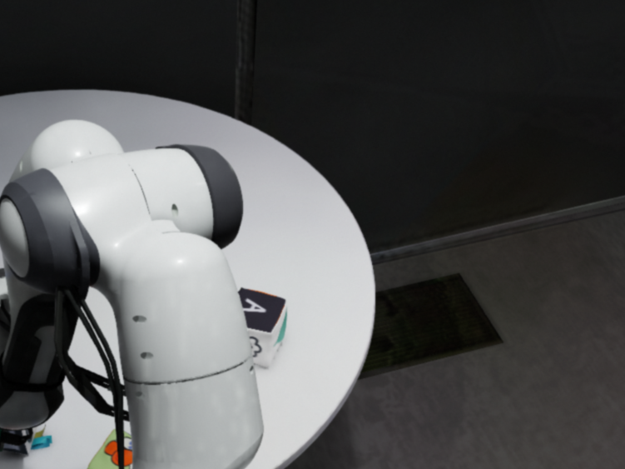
From the camera's point of view, is the point at <260, 122> more than 6.1 m away?
Answer: no
If you measured straight from the point at <359, 37> to the point at <402, 436> with a ruler, what would you get (m)? Use a full sentence.
Answer: The point at <359, 37> and the point at <402, 436> sit about 0.87 m from each other.
How far does the camera sit from the point at <359, 37> (m)? Use a full sentence.
Answer: The distance between the lens and the point at <359, 37> is 2.58 m.
